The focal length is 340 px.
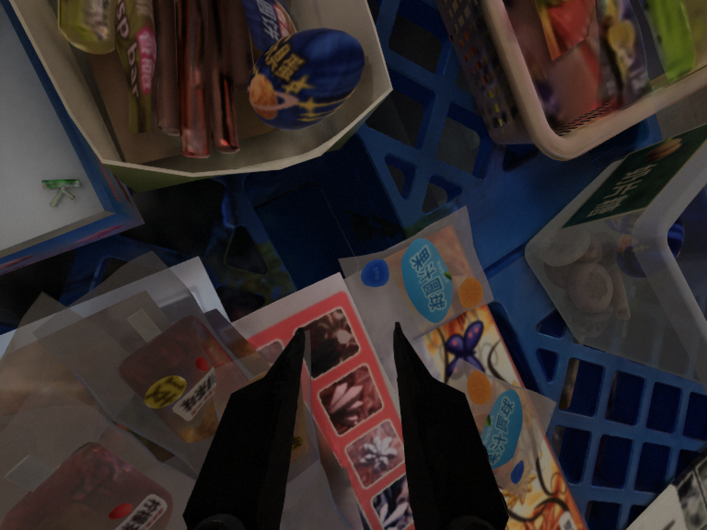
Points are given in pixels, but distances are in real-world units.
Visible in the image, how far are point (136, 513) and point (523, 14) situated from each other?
0.36 meters

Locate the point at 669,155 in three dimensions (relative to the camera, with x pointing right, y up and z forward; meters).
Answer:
(0.260, 0.090, 0.278)

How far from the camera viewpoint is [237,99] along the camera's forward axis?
0.22 meters

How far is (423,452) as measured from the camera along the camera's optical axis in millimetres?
64

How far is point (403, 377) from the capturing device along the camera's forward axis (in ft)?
0.29

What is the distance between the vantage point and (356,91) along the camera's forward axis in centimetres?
20.8

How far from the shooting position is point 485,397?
259mm

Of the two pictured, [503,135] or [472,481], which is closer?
[472,481]

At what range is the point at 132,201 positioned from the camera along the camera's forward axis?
210mm

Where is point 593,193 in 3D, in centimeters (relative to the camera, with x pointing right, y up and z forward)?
(21.9, 6.5, 30.9)

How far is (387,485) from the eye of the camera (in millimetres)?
225

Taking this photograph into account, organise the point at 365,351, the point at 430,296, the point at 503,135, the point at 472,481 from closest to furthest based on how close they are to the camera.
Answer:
the point at 472,481 < the point at 365,351 < the point at 430,296 < the point at 503,135

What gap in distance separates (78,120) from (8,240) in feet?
0.36

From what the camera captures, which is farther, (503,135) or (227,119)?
(503,135)

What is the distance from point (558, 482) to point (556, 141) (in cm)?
29.6

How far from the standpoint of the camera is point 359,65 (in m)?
0.17

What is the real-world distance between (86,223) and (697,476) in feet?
2.11
